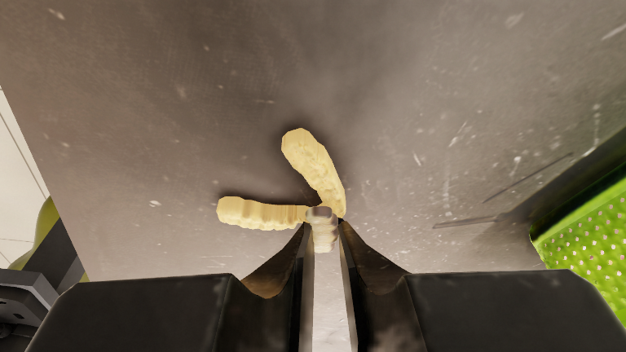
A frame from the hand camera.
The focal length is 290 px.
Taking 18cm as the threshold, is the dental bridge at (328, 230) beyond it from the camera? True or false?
False.
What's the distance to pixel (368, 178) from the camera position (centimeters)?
14.7cm.
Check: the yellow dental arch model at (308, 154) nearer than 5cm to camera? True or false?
False.
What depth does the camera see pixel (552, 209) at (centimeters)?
16.9cm.
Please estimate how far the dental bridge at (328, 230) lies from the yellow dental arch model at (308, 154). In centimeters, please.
4.2cm.
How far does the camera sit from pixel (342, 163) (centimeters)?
13.9cm.
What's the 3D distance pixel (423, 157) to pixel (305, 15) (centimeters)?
8.3cm.
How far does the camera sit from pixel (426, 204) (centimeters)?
16.3cm.
